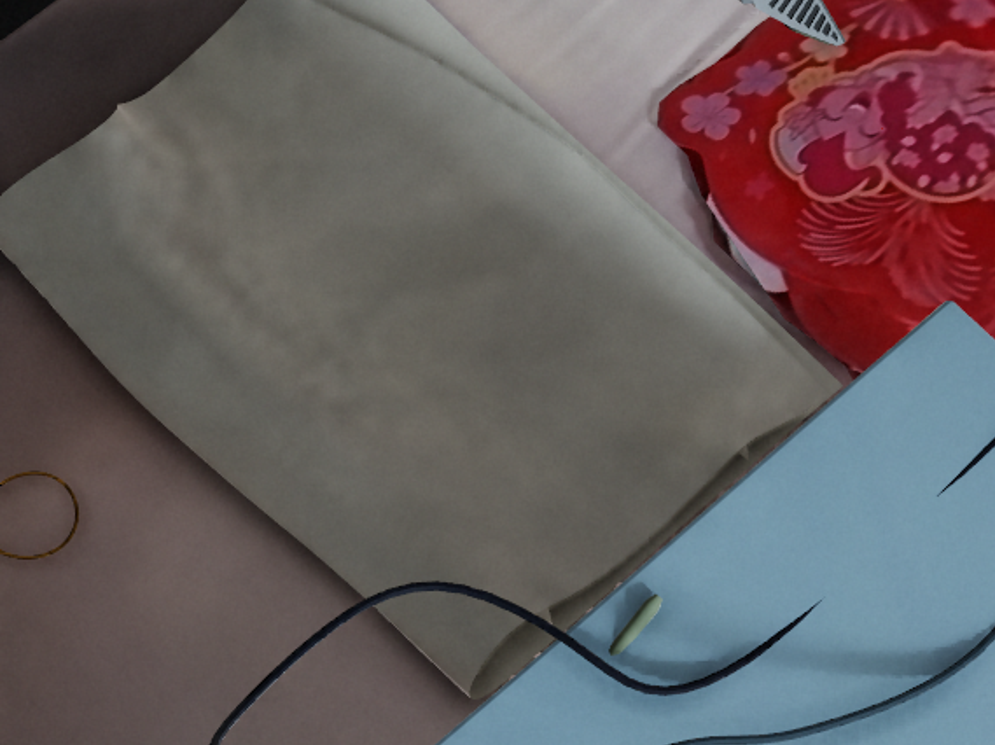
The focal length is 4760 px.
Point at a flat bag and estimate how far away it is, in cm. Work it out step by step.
Pixel: (404, 320)
Opposite edges: (235, 487), (569, 133)
Apparent size = sqrt((569 - 235)^2 + (487 - 133)^2) = 487 px
Physical size ≈ 22.1 cm
Depth = focal length * physical size / apparent size = 4760 * 22.1 / 487 = 216.0 cm
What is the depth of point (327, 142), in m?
2.113
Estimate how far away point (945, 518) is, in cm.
173.3
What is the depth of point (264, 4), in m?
2.146
